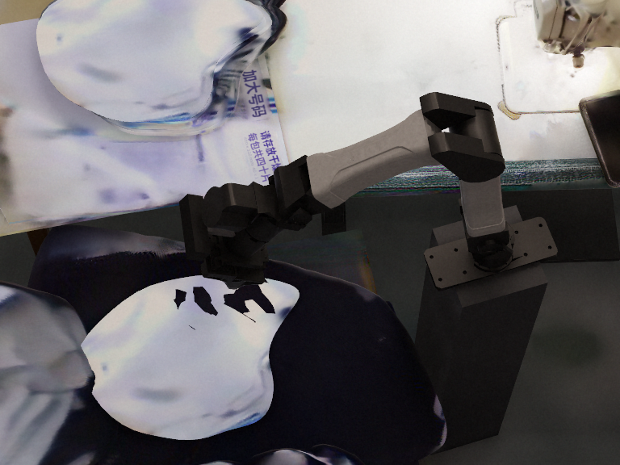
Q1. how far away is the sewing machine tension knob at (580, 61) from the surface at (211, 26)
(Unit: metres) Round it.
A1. 0.6m

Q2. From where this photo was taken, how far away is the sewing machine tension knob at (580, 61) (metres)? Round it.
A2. 2.5m

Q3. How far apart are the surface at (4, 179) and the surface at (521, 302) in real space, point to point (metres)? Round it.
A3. 0.8m

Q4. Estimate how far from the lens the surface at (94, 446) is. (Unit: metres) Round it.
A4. 2.4m

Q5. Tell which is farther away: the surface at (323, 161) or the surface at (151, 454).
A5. the surface at (151, 454)

